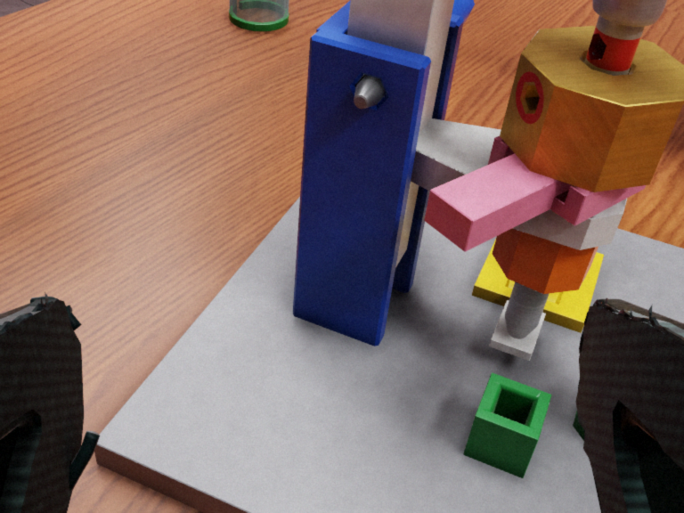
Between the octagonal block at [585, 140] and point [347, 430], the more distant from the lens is point [347, 430].
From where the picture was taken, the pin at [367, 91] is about 8.8 inches away.
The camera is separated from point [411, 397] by 10.8 inches.
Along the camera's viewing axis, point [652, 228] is 15.1 inches out.
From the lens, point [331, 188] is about 10.1 inches away.
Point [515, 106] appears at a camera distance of 8.8 inches.
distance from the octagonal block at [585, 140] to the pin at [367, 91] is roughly 2.4 inches
